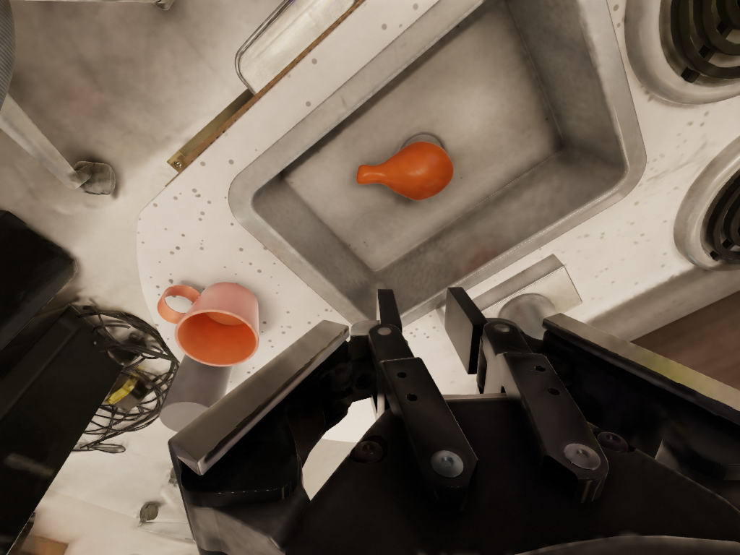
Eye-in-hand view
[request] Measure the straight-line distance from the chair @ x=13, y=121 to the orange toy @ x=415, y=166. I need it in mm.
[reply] About 678 mm
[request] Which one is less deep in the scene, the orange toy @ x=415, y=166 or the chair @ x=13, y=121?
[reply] The orange toy
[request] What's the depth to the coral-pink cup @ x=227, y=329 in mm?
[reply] About 307 mm
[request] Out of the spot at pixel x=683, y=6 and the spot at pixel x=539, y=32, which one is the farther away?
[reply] The spot at pixel x=539, y=32
